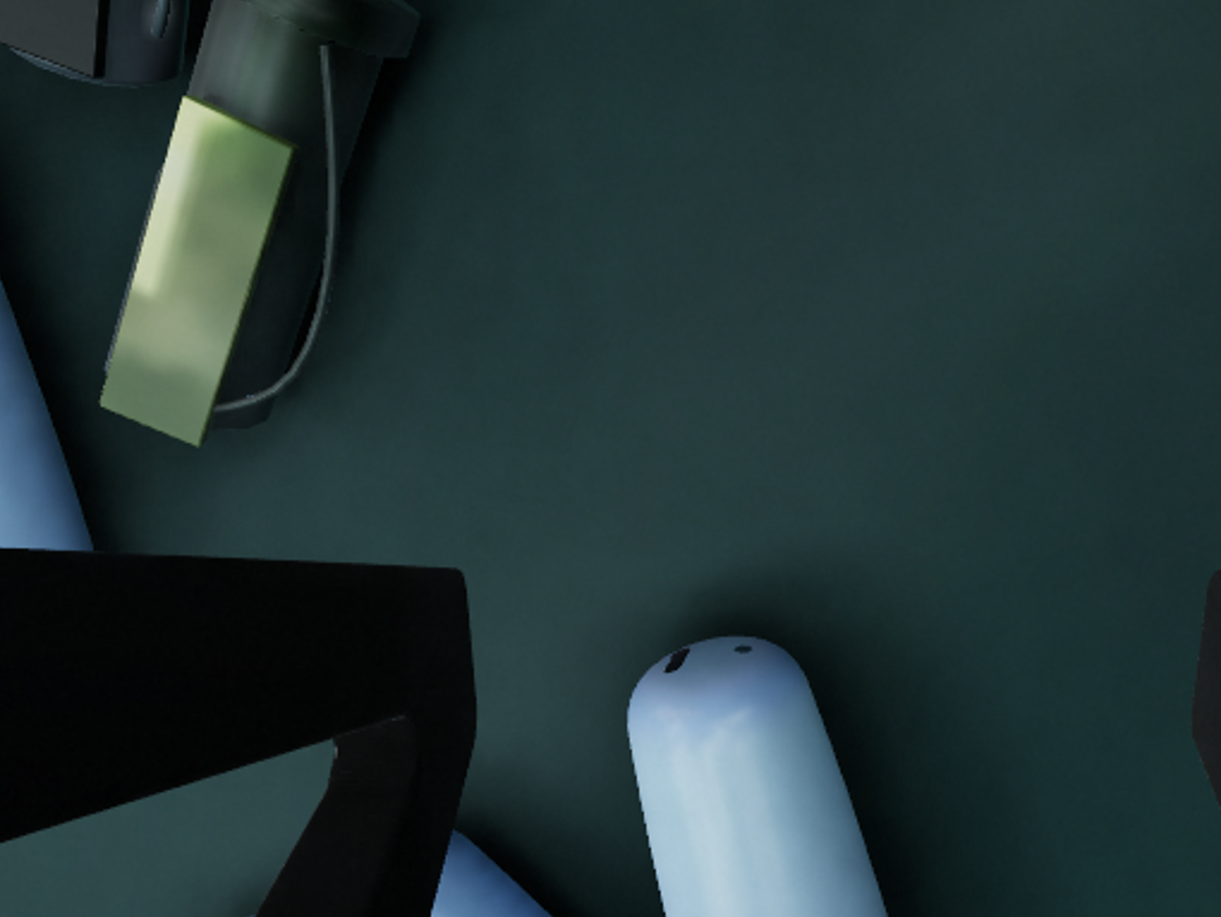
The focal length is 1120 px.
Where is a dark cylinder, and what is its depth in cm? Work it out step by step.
Position in the image: (211, 274)
Opposite edges: (155, 176), (337, 234)
Span in pixels = sqrt((337 - 155)^2 + (234 - 176)^2) = 191 px
Real span: about 2.7 cm
Distance = focal length * real span / span in pixels = 1120 * 2.7 / 191 = 15.8 cm
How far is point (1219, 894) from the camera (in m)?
0.206
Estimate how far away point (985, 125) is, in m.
0.169
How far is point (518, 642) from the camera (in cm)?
20.9
